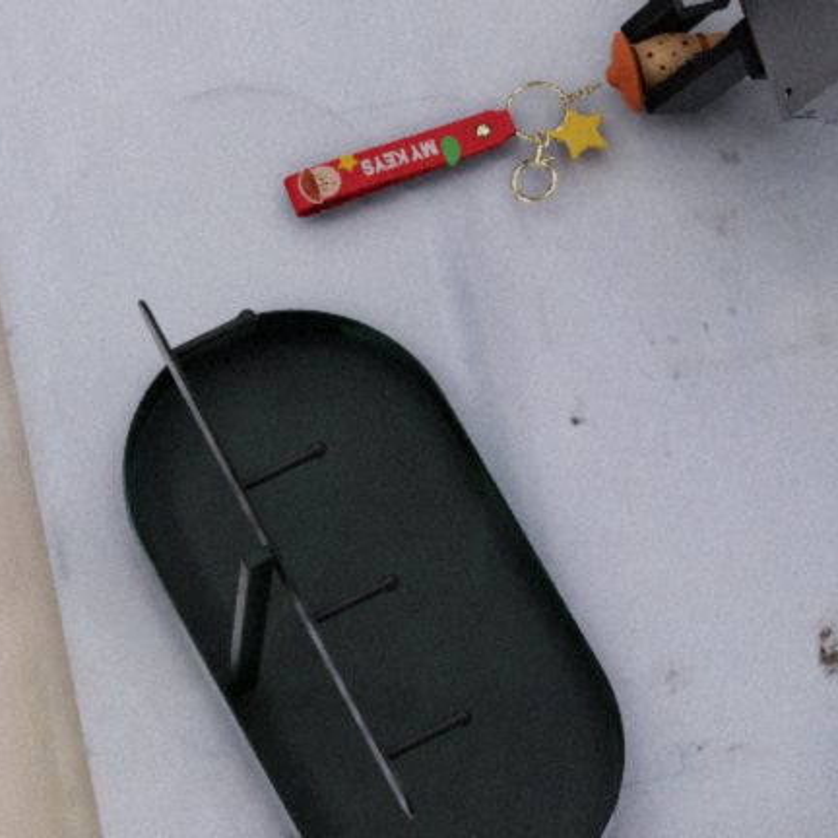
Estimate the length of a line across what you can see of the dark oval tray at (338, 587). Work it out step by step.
Actual size ≈ 15.6 cm
Endpoints: (199, 665), (503, 496)
Apparent size = sqrt((503 - 199)^2 + (665 - 496)^2) = 348 px
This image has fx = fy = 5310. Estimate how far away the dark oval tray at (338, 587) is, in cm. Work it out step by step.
Depth = focal length * actual size / apparent size = 5310 * 15.6 / 348 = 238.0 cm
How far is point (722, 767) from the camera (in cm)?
234.5
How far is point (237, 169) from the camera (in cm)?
243.1
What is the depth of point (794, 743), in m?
2.347
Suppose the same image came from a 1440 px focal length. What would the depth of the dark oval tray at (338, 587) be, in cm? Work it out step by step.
Depth = focal length * actual size / apparent size = 1440 * 15.6 / 348 = 64.6 cm
